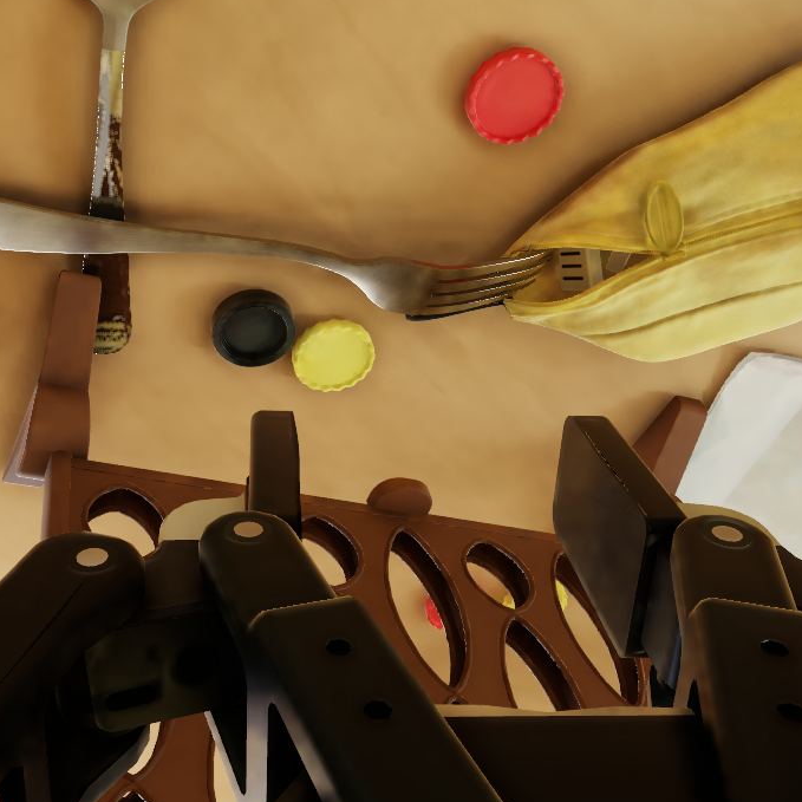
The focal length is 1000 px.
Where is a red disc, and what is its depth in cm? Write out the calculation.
Pixel: (520, 104)
Opposite edges: (477, 132), (550, 59)
Span in the image = √((550 − 477)² + (132 − 59)²) = 103 px
True span ≈ 3.2 cm
Distance = focal length × true span / span in the image = 1000 × 3.2 / 103 = 31.1 cm
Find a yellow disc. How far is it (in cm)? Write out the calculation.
Pixel: (328, 347)
Opposite edges: (294, 368), (371, 342)
Span in the image = √((371 − 294)² + (368 − 342)²) = 81 px
True span ≈ 3.1 cm
Distance = focal length × true span / span in the image = 1000 × 3.1 / 81 = 38.3 cm
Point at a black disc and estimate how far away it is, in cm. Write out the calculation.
Pixel: (258, 337)
Opposite edges: (210, 328), (296, 328)
Span in the image = 296 − 210 = 86 px
True span ≈ 3.2 cm
Distance = focal length × true span / span in the image = 1000 × 3.2 / 86 = 37.2 cm
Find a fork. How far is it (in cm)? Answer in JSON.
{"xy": [439, 285], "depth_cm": 33.5}
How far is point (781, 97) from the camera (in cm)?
32.5
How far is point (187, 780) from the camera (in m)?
0.260
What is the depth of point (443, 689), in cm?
31.5
